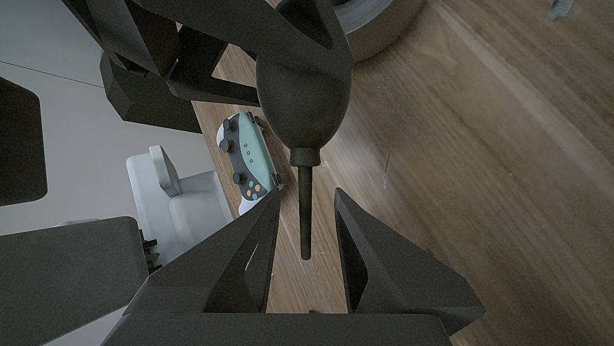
Ignoring sideways offset, the game controller at (252, 178) is ahead of the fingertips along the approach axis by 10.4 cm.
The left-right offset of the game controller at (252, 178) with respect to the end effector is 7.4 cm to the left.
Of pixel (319, 245) and pixel (517, 47), the one closer to the gripper's fingertips is pixel (319, 245).
